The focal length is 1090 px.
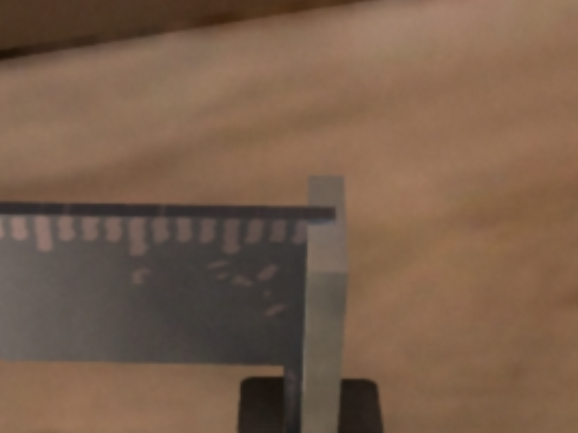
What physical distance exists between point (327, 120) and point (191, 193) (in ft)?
0.097

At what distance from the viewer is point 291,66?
183mm

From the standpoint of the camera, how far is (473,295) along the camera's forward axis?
0.714 feet

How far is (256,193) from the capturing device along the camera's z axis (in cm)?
20.1

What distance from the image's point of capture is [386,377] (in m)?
0.235

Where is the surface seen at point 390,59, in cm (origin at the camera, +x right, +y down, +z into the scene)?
(1.7, -2.5, 18.2)

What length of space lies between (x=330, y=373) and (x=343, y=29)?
0.188 ft

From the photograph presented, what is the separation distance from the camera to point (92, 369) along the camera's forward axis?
9.22 inches

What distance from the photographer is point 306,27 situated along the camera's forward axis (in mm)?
178

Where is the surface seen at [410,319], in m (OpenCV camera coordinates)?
(0.025, 0.021, 0.223)

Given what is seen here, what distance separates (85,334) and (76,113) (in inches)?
1.74

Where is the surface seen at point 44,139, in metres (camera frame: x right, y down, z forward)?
(-0.043, -0.013, 0.194)

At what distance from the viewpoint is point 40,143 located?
0.194 m

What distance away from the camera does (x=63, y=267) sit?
155 mm

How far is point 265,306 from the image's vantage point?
16.0 centimetres
